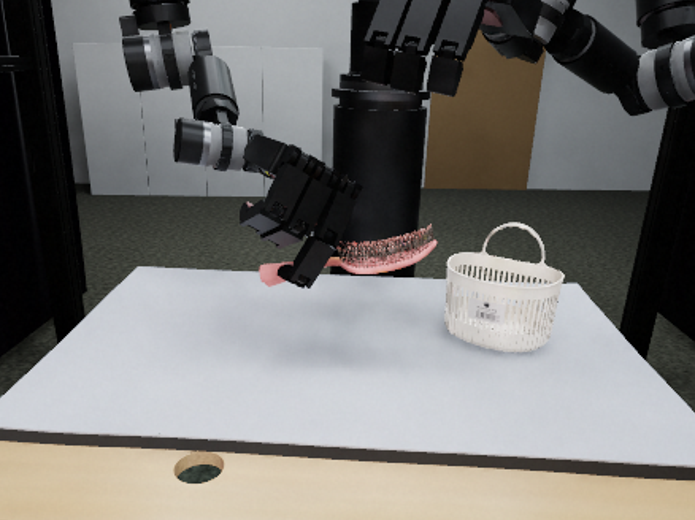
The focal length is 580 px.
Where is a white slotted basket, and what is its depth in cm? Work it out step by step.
Position in the image: (470, 313)
Endpoints: (445, 282), (559, 291)
Span in the image = sqrt((559 - 445)^2 + (291 - 282)^2) = 114 px
Physical span: about 15.2 cm
Depth = focal length * physical span / span in the image = 580 * 15.2 / 114 = 77.3 cm
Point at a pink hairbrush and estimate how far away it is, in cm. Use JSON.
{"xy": [357, 267], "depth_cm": 68.0}
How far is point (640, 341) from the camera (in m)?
2.07
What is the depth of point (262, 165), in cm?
68.8
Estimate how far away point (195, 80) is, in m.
0.99
